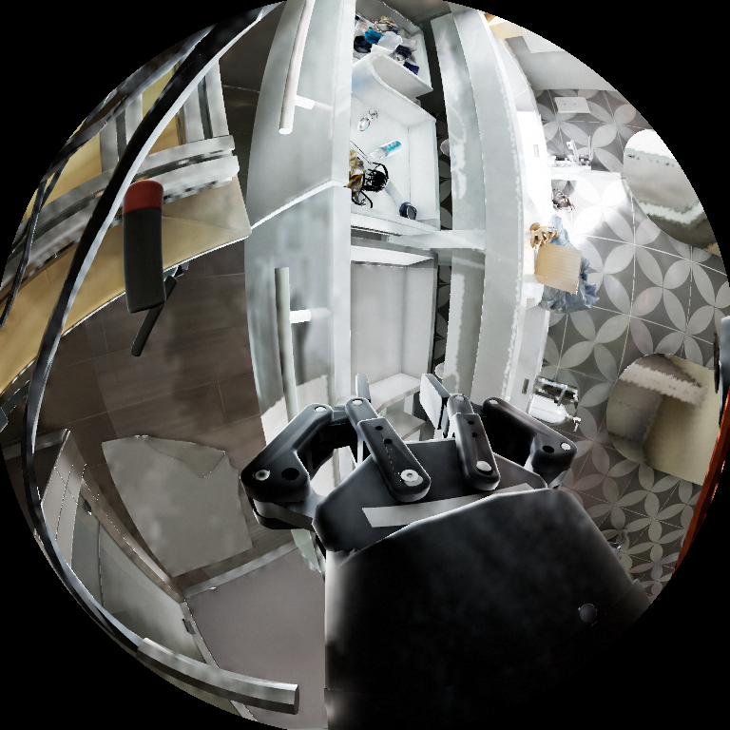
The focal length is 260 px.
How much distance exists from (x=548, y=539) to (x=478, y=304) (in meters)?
0.464

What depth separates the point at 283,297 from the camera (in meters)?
0.207

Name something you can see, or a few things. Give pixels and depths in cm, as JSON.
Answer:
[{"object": "box", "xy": [558, 272], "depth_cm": 35.9}, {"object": "mat", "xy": [192, 477], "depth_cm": 84.7}]

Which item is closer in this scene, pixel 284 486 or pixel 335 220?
pixel 284 486

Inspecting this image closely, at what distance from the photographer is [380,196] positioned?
1.402 feet

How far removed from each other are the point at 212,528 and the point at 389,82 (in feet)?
5.824

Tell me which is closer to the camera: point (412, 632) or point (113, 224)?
point (412, 632)

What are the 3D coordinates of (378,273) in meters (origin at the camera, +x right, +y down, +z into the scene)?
(0.028, -0.183, 0.491)

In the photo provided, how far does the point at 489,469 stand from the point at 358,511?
43mm

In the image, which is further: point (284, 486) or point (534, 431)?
point (534, 431)

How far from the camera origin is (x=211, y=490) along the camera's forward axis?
0.919 metres

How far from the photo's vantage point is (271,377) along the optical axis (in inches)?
13.54

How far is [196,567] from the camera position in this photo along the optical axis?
0.880 meters

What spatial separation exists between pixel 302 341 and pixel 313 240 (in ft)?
0.330

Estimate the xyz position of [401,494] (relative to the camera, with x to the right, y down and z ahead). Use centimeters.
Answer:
(1.1, 3.8, 6.7)

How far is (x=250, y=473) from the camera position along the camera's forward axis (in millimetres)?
75

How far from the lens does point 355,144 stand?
0.352 metres

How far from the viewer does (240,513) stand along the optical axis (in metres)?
1.049
